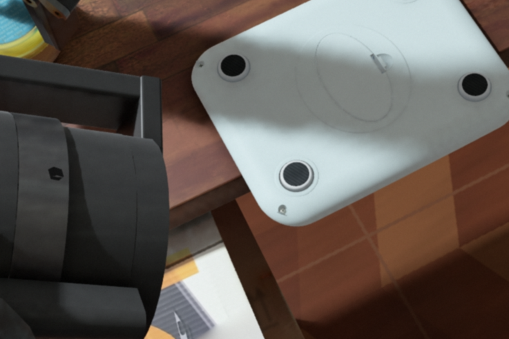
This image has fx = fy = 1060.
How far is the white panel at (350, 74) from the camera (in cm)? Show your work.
Physical size ≈ 6.0 cm
Edges: (316, 50), (391, 104)
Apparent size = √((391 − 316)² + (104 − 50)²) = 92 px
Distance from the camera = focal length × physical size ÷ apparent size = 1060 × 6.0 ÷ 92 = 69.1 cm
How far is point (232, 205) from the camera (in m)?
0.805
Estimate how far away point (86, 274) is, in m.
0.283
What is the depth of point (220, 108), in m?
0.653
